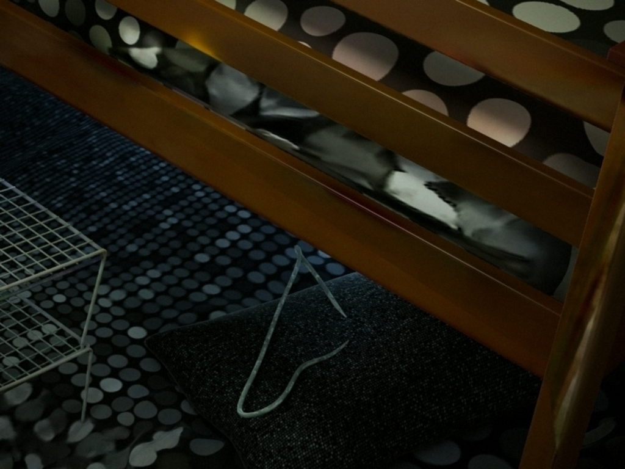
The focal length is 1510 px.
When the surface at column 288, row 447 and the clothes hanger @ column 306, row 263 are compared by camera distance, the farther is the clothes hanger @ column 306, row 263.
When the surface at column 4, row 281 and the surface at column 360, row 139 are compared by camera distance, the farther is the surface at column 4, row 281.
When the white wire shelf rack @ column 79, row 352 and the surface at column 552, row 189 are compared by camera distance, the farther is the white wire shelf rack @ column 79, row 352.
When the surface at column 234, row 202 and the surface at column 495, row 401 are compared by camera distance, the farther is the surface at column 234, row 202.
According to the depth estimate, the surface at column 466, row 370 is 8 feet from the camera.
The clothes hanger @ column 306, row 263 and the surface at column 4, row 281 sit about 2 feet from each other.
